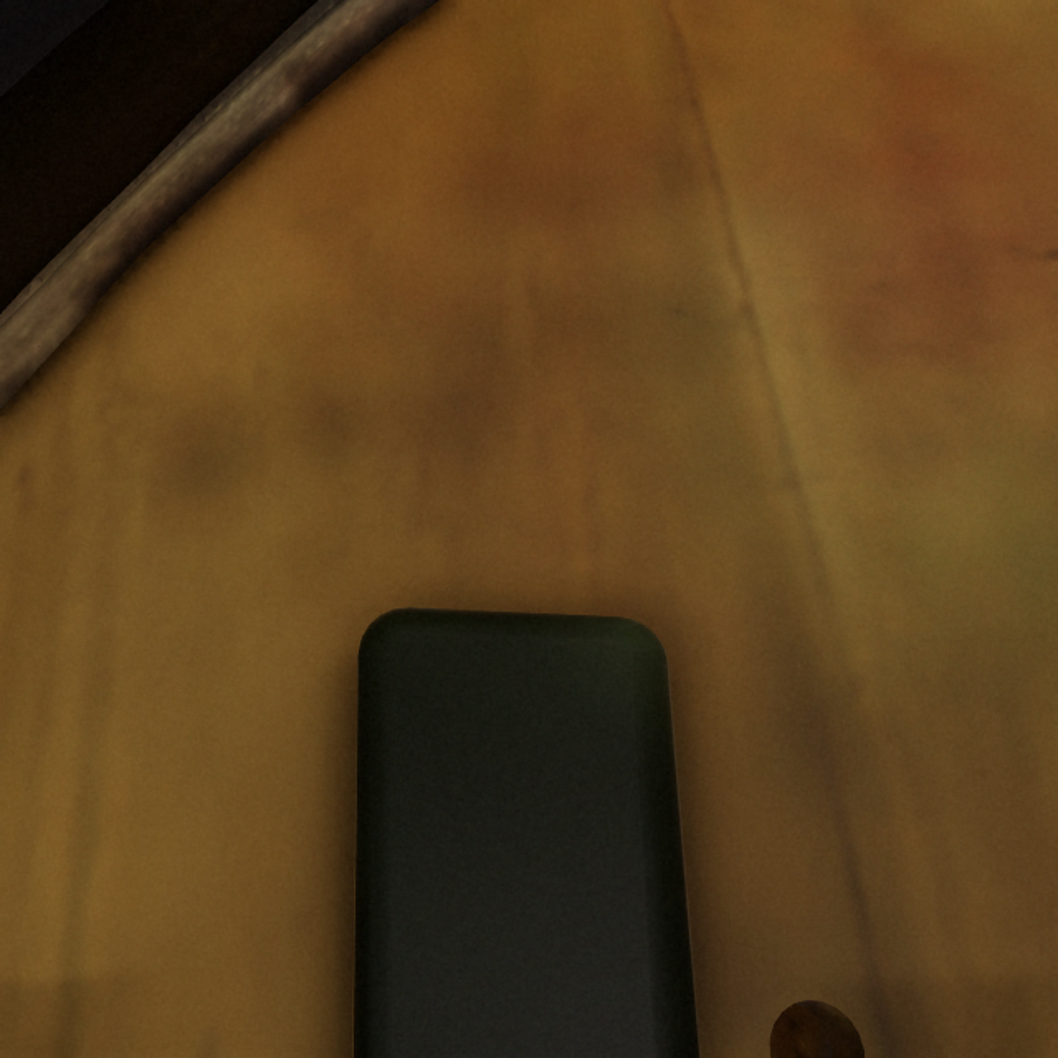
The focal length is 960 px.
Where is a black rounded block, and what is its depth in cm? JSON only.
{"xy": [526, 870], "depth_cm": 8.5}
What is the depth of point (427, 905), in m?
0.08
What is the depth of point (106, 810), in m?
0.10
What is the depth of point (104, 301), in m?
0.14
